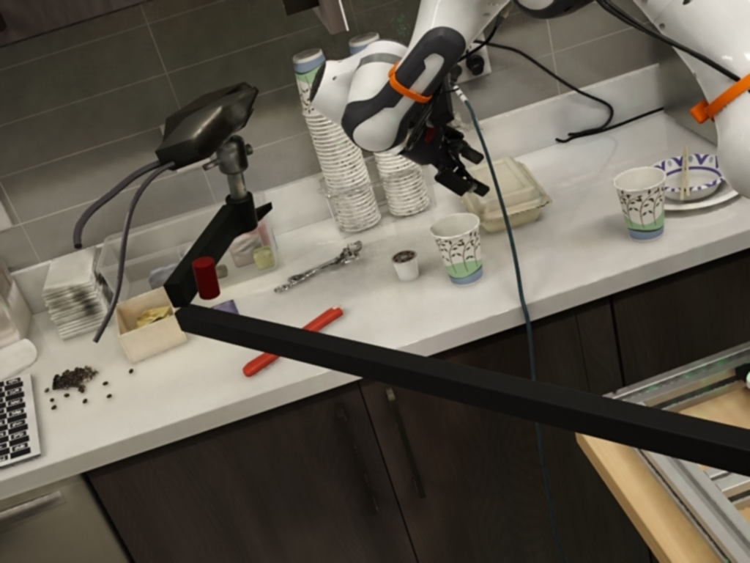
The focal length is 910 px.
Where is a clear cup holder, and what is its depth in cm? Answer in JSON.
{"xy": [347, 215], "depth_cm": 191.8}
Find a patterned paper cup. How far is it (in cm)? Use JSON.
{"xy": [459, 231], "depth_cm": 166.2}
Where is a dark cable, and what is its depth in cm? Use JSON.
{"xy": [521, 291], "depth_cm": 155.0}
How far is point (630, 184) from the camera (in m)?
1.63
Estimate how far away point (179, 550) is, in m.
1.66
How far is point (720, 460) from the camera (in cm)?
64.3
